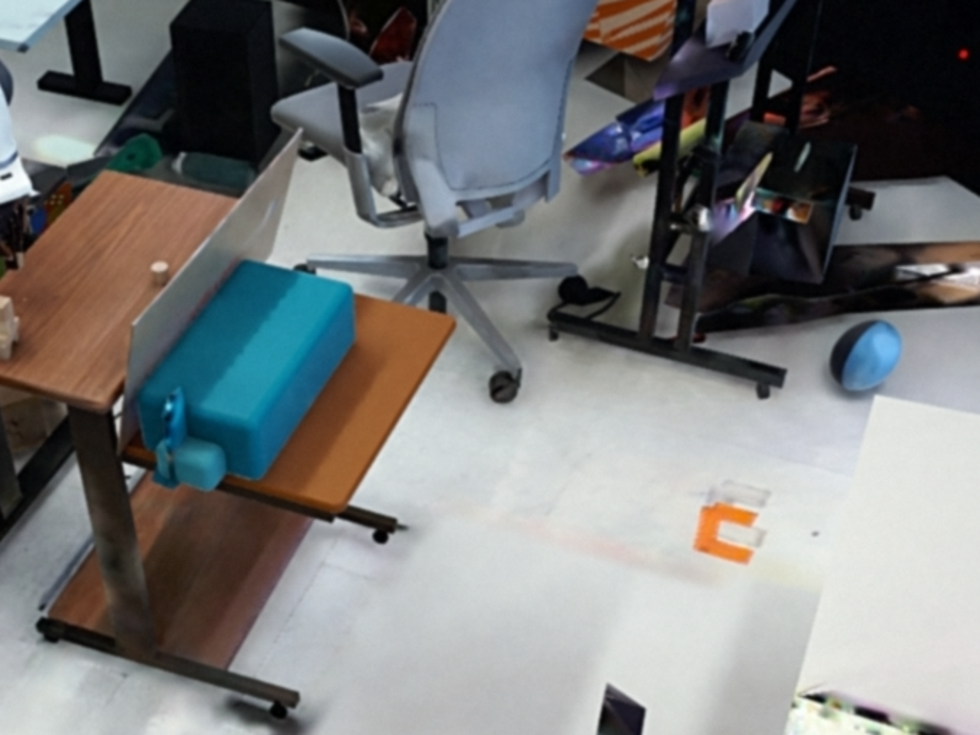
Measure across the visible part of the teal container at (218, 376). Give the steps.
Physical span ≈ 24.5 cm
Edges: (181, 336), (302, 418)
Apparent span = √((302 − 181)² + (418 − 336)²) = 146 px
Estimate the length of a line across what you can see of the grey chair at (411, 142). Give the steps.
Physical span ≈ 59.6 cm
Edges: (285, 128), (560, 159)
Apparent span = √((560 − 285)² + (159 − 128)²) = 277 px
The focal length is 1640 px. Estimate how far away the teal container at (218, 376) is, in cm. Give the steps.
Depth = focal length × physical span ÷ apparent span = 1640 × 24.5 ÷ 146 = 275.2 cm
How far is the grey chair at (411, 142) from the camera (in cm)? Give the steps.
Depth = focal length × physical span ÷ apparent span = 1640 × 59.6 ÷ 277 = 352.9 cm
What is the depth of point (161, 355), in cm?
273.1
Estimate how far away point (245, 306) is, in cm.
280.2
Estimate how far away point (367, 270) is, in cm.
390.7
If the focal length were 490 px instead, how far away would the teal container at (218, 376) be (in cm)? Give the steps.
Depth = focal length × physical span ÷ apparent span = 490 × 24.5 ÷ 146 = 82.2 cm
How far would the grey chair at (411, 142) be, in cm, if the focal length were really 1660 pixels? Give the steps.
Depth = focal length × physical span ÷ apparent span = 1660 × 59.6 ÷ 277 = 357.2 cm
